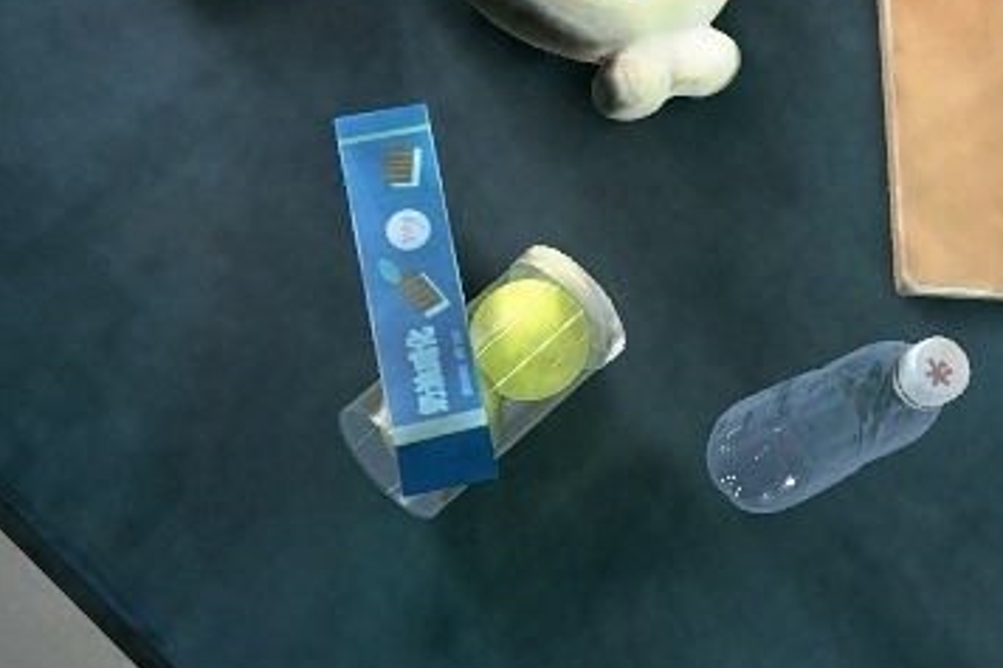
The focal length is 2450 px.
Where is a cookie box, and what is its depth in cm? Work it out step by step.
Location: (452, 458)
Edge pixels: (369, 308), (461, 290)
Size in the image = sqrt((461 - 369)^2 + (308 - 290)^2) = 94 px
Actual size: about 4.6 cm
Distance from the camera = focal length * actual size / size in the image = 2450 * 4.6 / 94 = 119.9 cm
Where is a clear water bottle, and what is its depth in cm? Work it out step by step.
Location: (843, 401)
Edge pixels: (796, 378), (845, 475)
Size in the image = sqrt((845 - 796)^2 + (475 - 378)^2) = 109 px
Actual size: about 5.7 cm
Distance from the camera = focal length * actual size / size in the image = 2450 * 5.7 / 109 = 128.1 cm
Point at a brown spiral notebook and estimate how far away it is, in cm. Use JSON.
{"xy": [964, 77], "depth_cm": 151.0}
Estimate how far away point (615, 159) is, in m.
1.40
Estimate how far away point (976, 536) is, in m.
1.43
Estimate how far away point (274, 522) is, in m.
1.26
